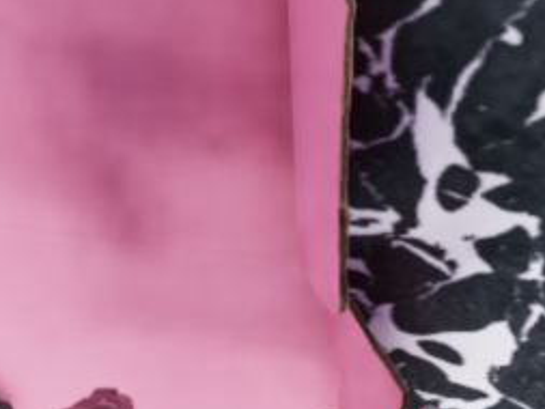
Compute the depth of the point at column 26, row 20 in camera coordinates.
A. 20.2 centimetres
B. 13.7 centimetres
B.
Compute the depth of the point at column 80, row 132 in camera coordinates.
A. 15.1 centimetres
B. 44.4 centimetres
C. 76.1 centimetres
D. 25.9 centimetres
A.
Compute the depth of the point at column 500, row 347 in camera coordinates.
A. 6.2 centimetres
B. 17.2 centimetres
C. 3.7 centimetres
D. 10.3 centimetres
B.
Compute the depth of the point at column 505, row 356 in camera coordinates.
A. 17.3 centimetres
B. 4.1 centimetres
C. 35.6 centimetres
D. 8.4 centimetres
A.
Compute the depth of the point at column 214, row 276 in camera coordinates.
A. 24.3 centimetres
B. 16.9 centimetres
B.
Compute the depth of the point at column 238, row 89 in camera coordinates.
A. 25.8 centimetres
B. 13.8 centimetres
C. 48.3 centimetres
B.
